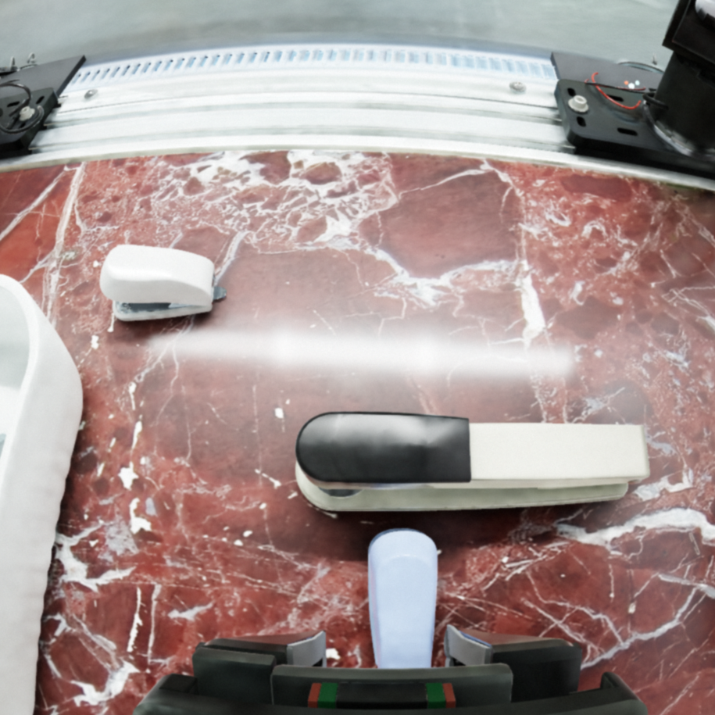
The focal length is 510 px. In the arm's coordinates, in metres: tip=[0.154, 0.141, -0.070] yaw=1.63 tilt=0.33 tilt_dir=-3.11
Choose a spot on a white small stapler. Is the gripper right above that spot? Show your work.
White small stapler: pixel (151, 285)
Where the gripper would land: (387, 641)
Error right in the image ≈ -0.116 m
Error up in the image ≈ 0.155 m
Image right, in the arm's axes = (cos(yaw), sin(yaw)) = (cos(1.63), sin(1.63)) = (-0.059, 0.998)
Image up, in the arm's axes = (-sin(yaw), cos(yaw)) = (-0.998, -0.059)
Move = error right × image right + error up × image up = -0.116 × (-0.059, 0.998) + 0.155 × (-0.998, -0.059) = (-0.148, -0.125) m
Target = tip + move = (0.154, 0.141) + (-0.148, -0.125) = (0.006, 0.016) m
Distance to move = √((-0.148)² + (-0.125)²) = 0.194 m
Lined up (within 0.02 m)? 0.194 ≥ 0.02, so no
